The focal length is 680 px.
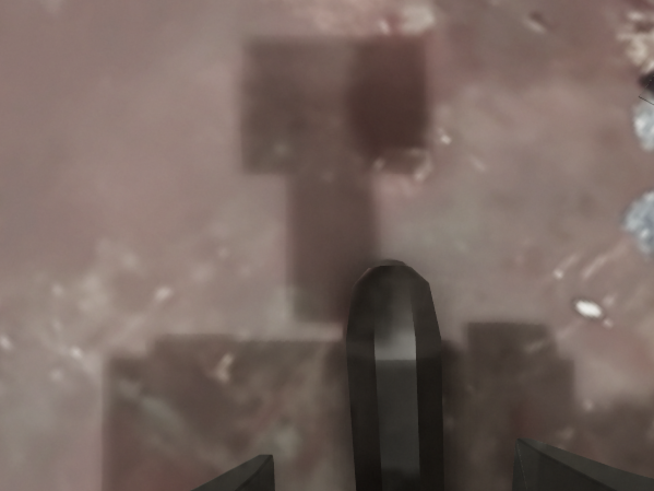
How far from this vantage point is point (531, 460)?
110mm

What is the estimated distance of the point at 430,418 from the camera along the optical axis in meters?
0.137

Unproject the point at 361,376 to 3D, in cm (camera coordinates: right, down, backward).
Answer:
(0.7, 2.7, -13.9)

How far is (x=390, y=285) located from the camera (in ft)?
0.461

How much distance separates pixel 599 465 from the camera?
0.305ft

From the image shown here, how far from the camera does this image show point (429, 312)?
14.2cm

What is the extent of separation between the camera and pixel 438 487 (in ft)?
0.445

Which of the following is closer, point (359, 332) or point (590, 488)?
point (590, 488)

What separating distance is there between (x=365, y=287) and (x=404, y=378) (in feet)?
0.069

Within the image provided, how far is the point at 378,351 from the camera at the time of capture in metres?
0.137

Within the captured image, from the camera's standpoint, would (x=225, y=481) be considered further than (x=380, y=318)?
No

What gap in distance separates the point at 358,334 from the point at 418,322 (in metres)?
0.013

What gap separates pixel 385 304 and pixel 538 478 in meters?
0.047

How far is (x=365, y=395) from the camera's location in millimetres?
138

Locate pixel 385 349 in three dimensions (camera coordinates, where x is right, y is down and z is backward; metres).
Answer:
(0.012, 0.021, -0.137)
